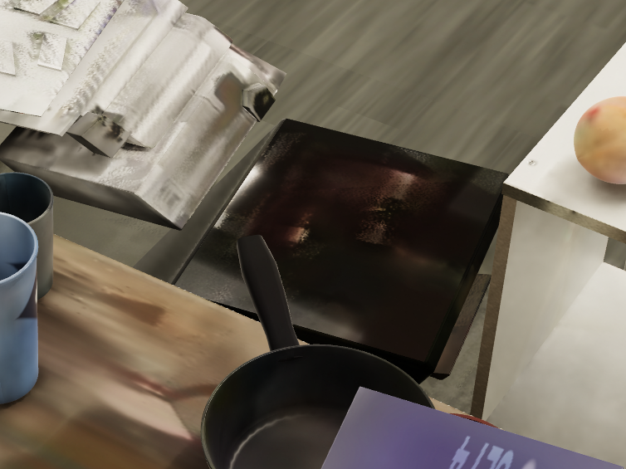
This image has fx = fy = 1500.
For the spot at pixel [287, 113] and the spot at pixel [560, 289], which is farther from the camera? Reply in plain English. Of the spot at pixel [287, 113] and the spot at pixel [560, 289], the more remote from the camera is the spot at pixel [287, 113].
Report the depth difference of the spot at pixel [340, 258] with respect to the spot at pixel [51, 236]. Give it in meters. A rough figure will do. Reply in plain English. The spot at pixel [340, 258] is more remote from the camera than the spot at pixel [51, 236] by 0.5 m.
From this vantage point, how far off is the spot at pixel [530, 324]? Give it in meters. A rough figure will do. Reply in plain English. From the viewpoint of this photo, the spot at pixel [530, 324] is 1.5 m away.
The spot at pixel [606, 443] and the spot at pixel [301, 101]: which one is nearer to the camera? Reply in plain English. Weighing the spot at pixel [606, 443] against the spot at pixel [301, 101] for camera distance, the nearer is the spot at pixel [606, 443].
